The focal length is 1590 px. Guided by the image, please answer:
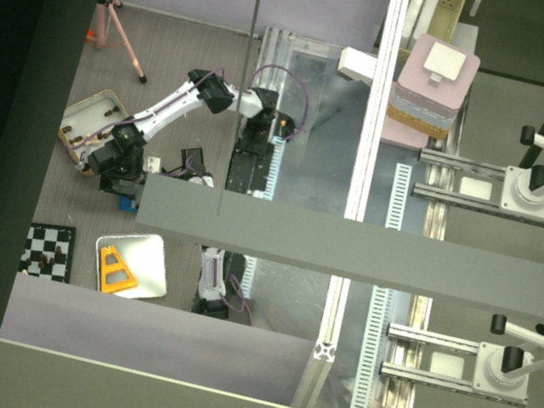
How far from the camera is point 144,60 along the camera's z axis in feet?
14.60

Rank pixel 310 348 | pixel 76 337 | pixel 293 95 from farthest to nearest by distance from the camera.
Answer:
1. pixel 293 95
2. pixel 76 337
3. pixel 310 348

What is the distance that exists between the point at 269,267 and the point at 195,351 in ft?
2.85

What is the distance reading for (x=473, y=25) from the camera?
460.6 cm

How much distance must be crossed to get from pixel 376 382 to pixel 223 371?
76.9 cm

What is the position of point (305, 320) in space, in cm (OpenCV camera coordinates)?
(8.8, 30.8, 418.8)

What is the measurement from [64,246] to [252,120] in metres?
0.61

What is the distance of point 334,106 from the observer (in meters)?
4.45

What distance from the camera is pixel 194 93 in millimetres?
3961

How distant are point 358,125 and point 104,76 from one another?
72.1 cm

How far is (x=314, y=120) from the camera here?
442.9cm

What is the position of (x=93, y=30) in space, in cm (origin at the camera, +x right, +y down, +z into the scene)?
(-50.4, -48.9, 447.3)

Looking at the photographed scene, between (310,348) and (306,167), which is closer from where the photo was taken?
(310,348)

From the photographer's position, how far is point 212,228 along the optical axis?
7.376ft

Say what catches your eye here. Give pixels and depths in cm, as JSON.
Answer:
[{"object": "white square block", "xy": [444, 57], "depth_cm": 428.8}, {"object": "pink music stand", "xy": [101, 19], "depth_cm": 428.2}, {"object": "square tin lid", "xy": [144, 260], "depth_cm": 420.7}]

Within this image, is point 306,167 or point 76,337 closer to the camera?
point 76,337

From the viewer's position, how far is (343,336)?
4182 mm

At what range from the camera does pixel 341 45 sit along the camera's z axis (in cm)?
455.5
